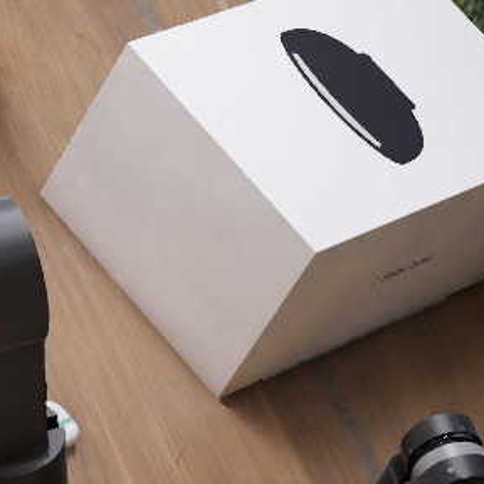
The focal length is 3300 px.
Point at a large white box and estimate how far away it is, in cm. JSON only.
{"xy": [200, 160], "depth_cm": 283.2}
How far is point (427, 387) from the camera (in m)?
3.025
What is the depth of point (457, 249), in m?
3.033
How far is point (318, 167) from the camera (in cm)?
284.7
